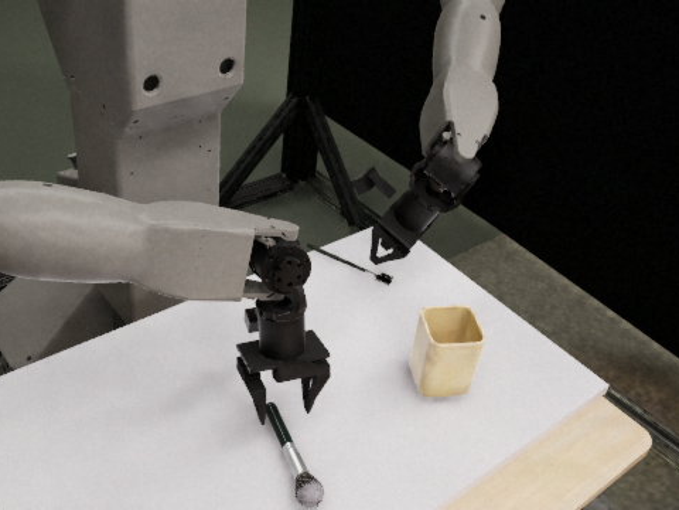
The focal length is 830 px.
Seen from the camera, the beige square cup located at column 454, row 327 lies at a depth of 1.19 metres.
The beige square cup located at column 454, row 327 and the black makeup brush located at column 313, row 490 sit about 0.33 metres from each other.
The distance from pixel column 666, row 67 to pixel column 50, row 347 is 1.59 metres.
